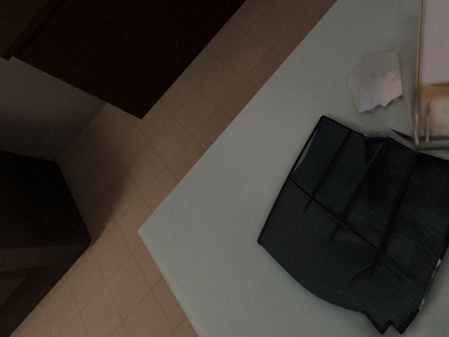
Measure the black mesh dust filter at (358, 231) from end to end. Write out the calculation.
True size ~ 31.1 cm
Edge pixels: (327, 301), (398, 142)
Size in the image = sqrt((398 - 327)**2 + (301 - 142)**2) = 174 px
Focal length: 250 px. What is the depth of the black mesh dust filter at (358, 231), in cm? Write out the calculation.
Depth = focal length * true size / size in the image = 250 * 31.1 / 174 = 44.7 cm
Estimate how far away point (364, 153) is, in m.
0.47
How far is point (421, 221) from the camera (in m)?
0.41
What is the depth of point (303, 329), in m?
0.44
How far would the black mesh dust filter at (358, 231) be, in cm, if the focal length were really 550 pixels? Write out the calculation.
Depth = focal length * true size / size in the image = 550 * 31.1 / 174 = 98.3 cm
